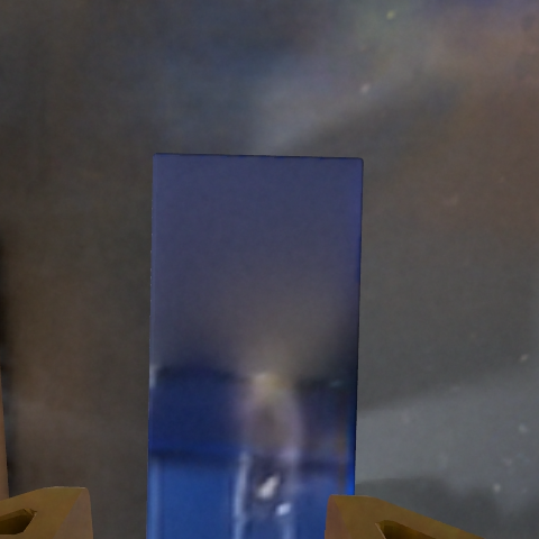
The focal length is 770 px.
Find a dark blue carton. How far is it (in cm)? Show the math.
Location: (266, 464)
Edge pixels: (149, 345), (357, 350)
Span in the image = sqrt((357 - 149)**2 + (350 - 345)**2) = 208 px
Physical span ~ 5.0 cm
Depth = focal length * physical span / span in the image = 770 * 5.0 / 208 = 18.5 cm
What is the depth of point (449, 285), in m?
0.35
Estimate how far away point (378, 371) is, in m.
0.35
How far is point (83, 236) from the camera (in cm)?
35.1
